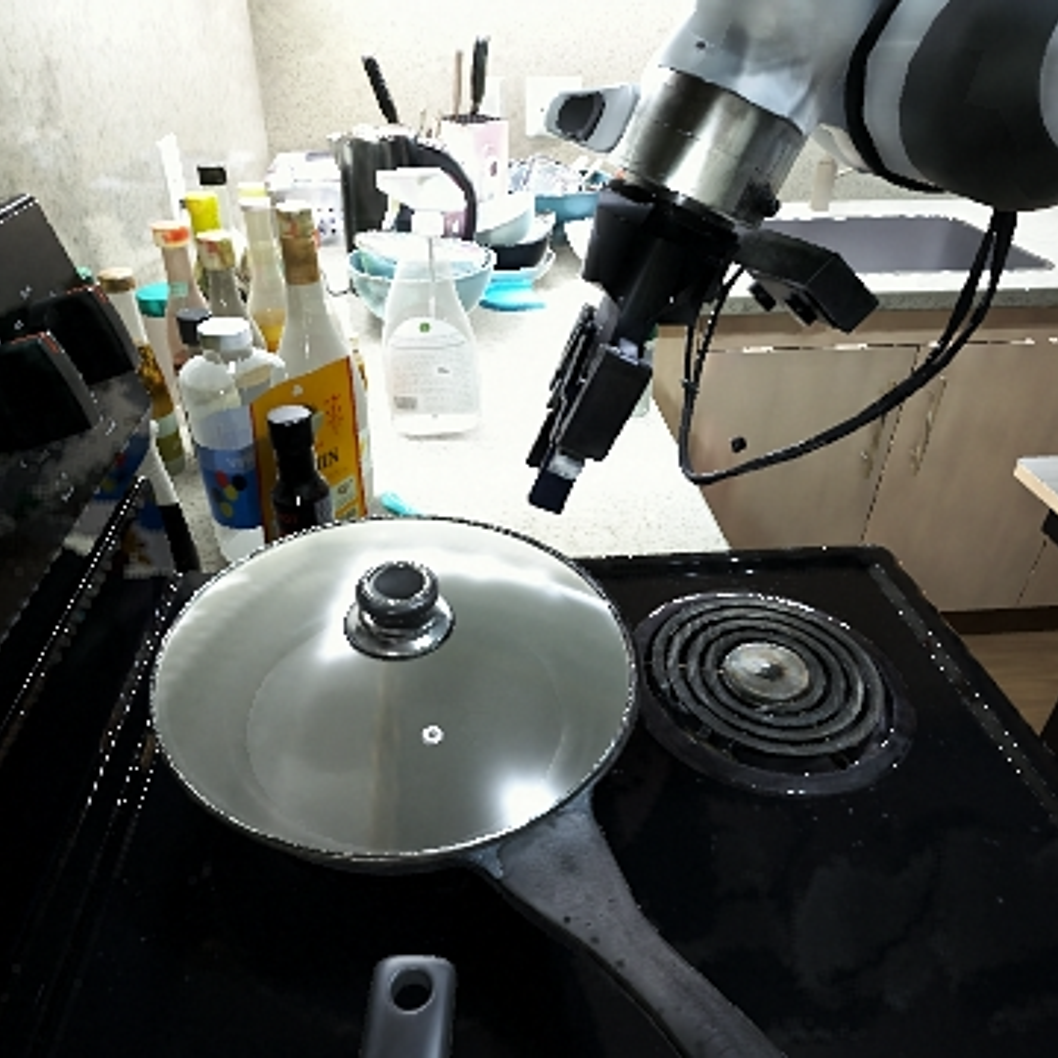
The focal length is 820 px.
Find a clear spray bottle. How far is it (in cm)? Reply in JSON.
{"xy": [433, 330], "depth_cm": 89.1}
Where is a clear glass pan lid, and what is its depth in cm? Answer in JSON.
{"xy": [498, 689], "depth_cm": 42.4}
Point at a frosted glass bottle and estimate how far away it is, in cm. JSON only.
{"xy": [312, 330], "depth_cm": 71.6}
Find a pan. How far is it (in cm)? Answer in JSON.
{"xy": [592, 886], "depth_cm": 35.6}
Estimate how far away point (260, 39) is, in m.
1.65
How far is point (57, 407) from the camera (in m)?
0.40
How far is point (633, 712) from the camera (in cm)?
44.1
